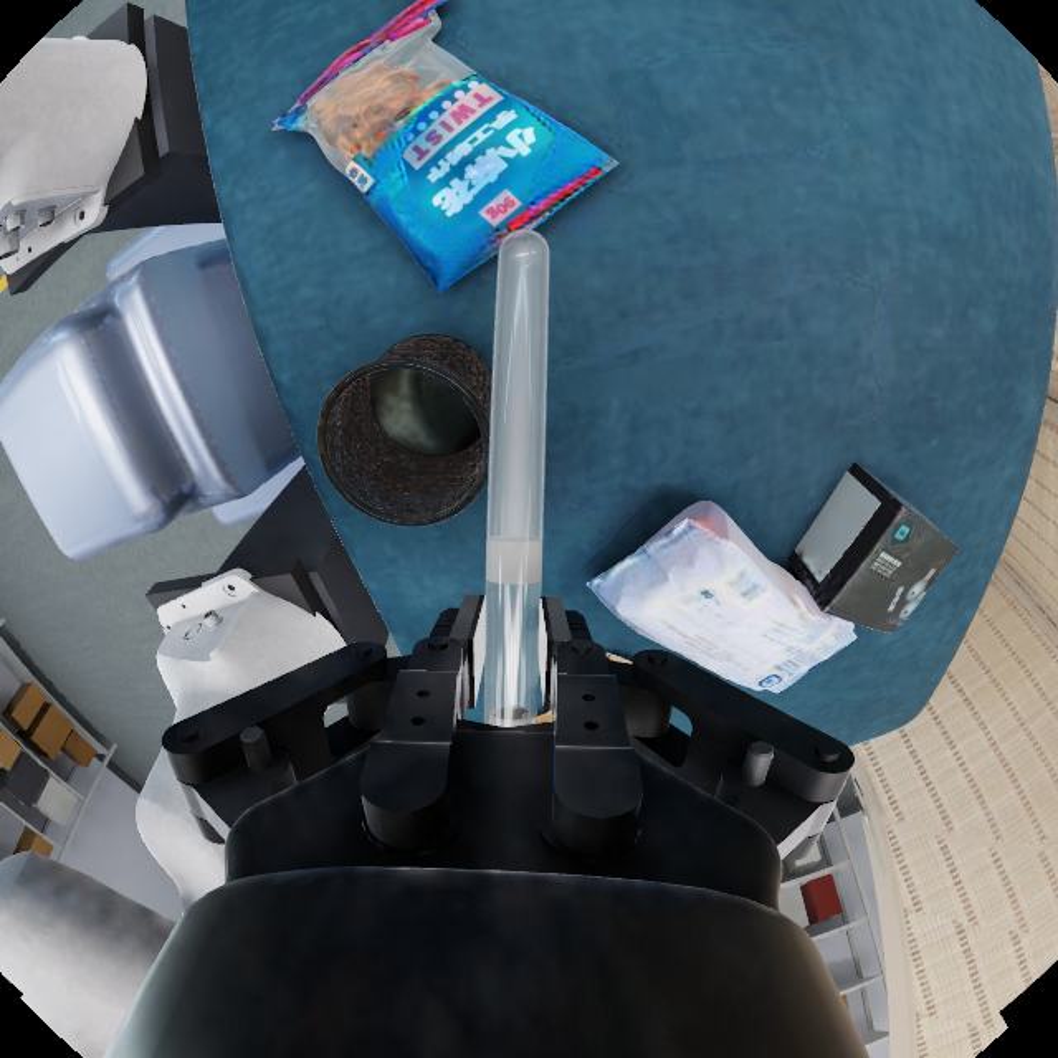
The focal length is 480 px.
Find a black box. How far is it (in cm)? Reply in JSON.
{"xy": [863, 556], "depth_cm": 28.6}
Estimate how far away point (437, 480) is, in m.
0.28
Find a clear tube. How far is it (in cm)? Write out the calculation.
Position in the image: (511, 670)
Edges: (488, 476), (545, 478)
Apparent size = sqrt((545 - 488)^2 + (478 - 476)^2) = 57 px
Real size ≈ 1.8 cm
Distance = focal length * real size / apparent size = 480 * 1.8 / 57 = 15.2 cm
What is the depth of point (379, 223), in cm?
23.5
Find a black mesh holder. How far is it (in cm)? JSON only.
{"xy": [438, 409], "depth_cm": 29.8}
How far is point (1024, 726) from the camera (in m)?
0.42
